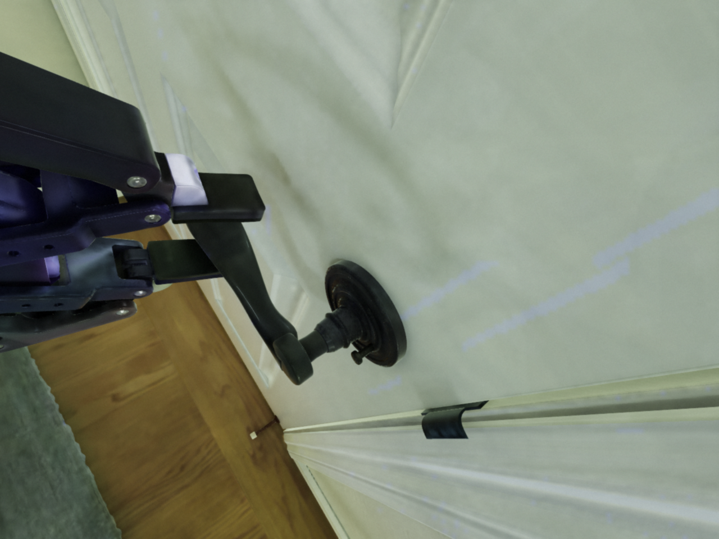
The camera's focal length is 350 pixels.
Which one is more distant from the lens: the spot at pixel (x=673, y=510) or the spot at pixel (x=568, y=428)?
spot at pixel (x=568, y=428)
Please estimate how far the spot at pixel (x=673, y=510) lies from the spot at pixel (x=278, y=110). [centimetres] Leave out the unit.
20.3
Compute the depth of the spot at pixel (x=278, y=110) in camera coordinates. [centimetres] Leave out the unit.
17.4
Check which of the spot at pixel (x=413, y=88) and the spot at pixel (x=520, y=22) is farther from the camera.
spot at pixel (x=413, y=88)
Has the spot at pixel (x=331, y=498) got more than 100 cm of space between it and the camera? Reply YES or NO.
NO
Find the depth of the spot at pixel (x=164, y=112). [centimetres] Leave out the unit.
37.7
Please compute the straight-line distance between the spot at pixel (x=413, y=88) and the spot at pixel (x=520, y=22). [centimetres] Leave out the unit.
3.5
